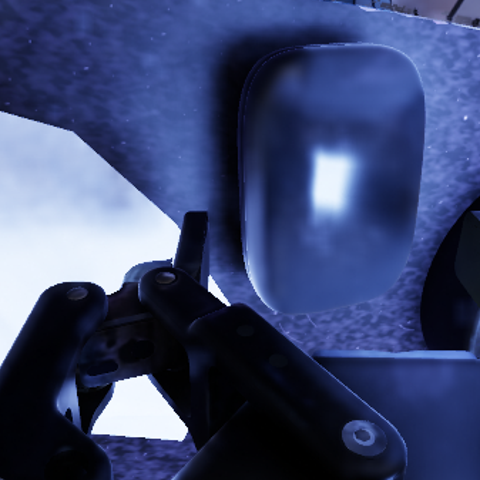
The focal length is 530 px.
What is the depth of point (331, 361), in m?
0.096
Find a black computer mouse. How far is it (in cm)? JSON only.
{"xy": [329, 164], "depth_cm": 15.6}
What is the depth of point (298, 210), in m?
0.160
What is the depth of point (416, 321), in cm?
23.6
